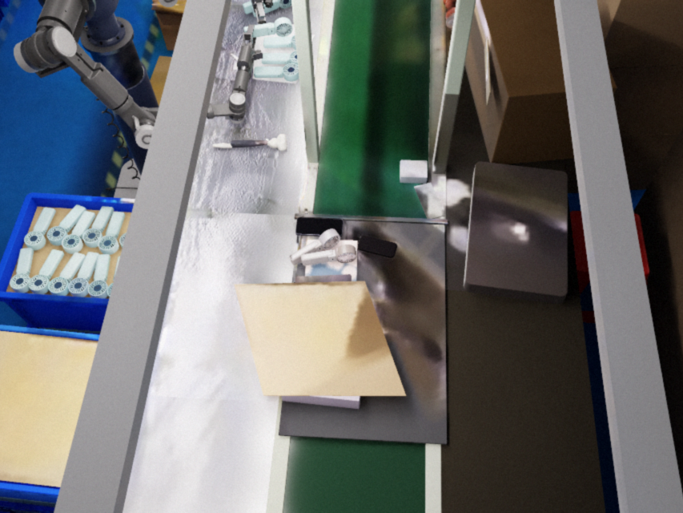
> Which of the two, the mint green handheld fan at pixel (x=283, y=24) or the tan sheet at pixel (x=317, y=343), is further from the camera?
mint green handheld fan
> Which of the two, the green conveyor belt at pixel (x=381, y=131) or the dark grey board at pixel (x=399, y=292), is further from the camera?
green conveyor belt
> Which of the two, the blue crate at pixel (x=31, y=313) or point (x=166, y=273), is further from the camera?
blue crate at pixel (x=31, y=313)
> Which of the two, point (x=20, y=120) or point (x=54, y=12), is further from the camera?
point (x=20, y=120)
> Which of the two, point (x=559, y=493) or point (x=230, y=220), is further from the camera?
point (x=230, y=220)
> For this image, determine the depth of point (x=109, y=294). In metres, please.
2.48
